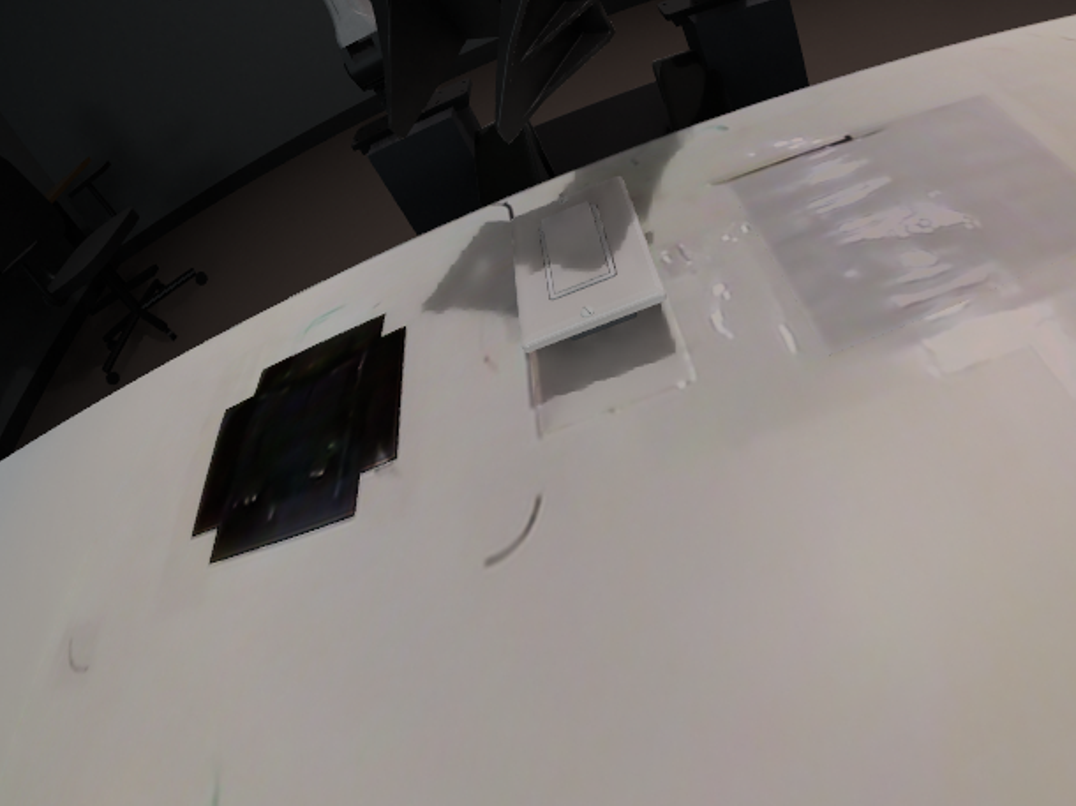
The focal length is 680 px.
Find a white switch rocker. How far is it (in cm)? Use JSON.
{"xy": [582, 254], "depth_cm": 31.9}
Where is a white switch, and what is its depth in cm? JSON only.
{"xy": [621, 305], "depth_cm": 28.8}
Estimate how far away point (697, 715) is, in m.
0.192
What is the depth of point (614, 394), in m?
0.294
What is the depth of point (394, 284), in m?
0.427
